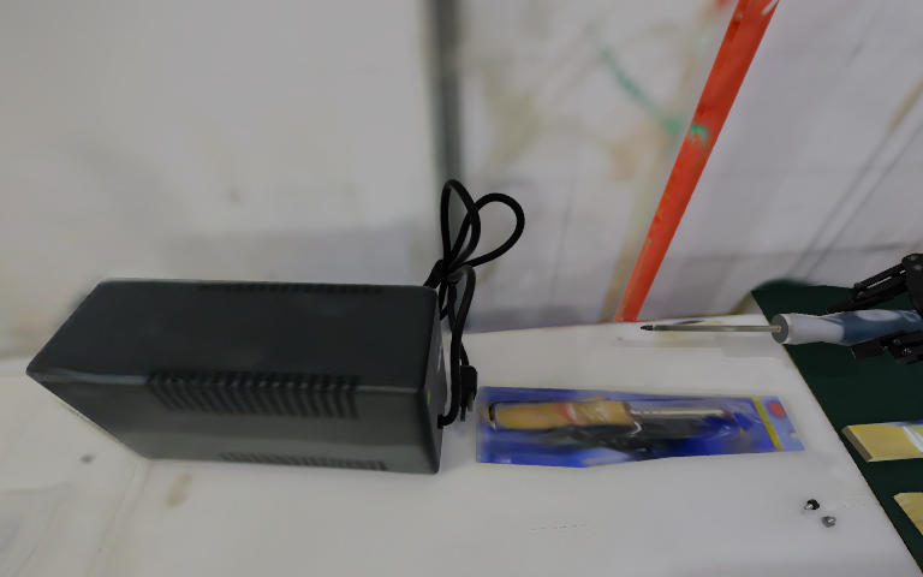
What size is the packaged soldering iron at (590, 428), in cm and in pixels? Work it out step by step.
True span ≈ 28.6 cm
Edges: (476, 425), (797, 435)
Span in the image = √((797 - 476)² + (435 - 425)²) = 321 px
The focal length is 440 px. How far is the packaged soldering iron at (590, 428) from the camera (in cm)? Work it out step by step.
Depth = focal length × true span / span in the image = 440 × 28.6 / 321 = 39.2 cm
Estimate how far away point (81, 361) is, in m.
0.30
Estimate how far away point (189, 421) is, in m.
0.33
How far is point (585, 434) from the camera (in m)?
0.39
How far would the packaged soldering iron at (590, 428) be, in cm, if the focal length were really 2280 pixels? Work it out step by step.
Depth = focal length × true span / span in the image = 2280 × 28.6 / 321 = 203.1 cm
